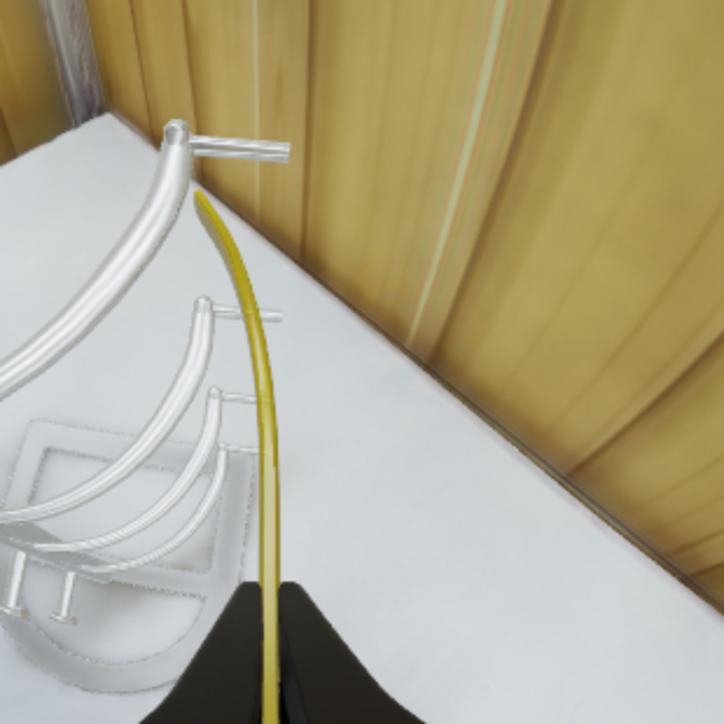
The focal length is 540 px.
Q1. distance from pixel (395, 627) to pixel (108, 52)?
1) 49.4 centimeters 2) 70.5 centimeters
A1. 1

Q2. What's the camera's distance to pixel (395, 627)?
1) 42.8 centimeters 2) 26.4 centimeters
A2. 2

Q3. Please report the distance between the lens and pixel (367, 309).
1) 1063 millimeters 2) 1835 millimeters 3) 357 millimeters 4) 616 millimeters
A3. 3

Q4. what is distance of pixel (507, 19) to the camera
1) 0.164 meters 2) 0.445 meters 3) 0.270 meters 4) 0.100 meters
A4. 1

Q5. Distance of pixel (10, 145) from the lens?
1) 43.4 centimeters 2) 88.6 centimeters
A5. 1

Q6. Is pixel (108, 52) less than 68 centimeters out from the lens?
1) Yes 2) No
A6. 1

